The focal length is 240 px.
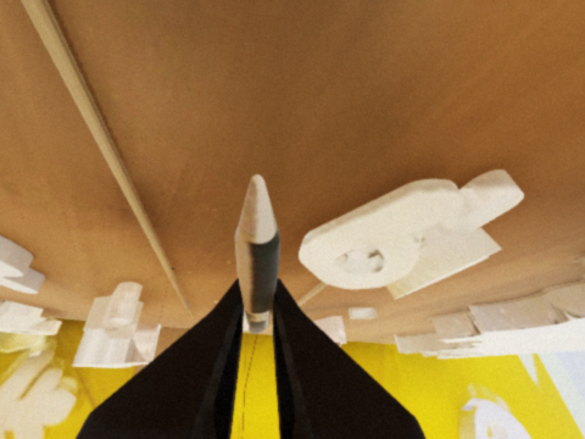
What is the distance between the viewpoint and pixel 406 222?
0.08 meters

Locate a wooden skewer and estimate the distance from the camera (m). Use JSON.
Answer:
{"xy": [72, 78], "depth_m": 0.042}

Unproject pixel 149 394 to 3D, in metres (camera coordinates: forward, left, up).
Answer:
(0.043, 0.028, -0.034)

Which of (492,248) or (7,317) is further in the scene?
(7,317)

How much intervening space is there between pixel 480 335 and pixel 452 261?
0.18 m

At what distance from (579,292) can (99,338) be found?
0.31m

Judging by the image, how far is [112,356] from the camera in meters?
0.14

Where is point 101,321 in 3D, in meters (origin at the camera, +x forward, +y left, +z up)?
(0.147, 0.129, -0.069)

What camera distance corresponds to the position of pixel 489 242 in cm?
8.9

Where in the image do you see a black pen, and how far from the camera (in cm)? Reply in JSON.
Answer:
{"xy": [256, 266], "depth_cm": 6.5}

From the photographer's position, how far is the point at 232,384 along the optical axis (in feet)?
0.28

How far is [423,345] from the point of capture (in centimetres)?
32.8

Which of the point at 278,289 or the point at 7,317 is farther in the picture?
the point at 7,317

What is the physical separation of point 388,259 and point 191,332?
69 mm

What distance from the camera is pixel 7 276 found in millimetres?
99

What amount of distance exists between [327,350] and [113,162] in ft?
0.24

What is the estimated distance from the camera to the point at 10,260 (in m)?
0.09

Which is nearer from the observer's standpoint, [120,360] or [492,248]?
[492,248]

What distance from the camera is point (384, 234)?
0.09 m
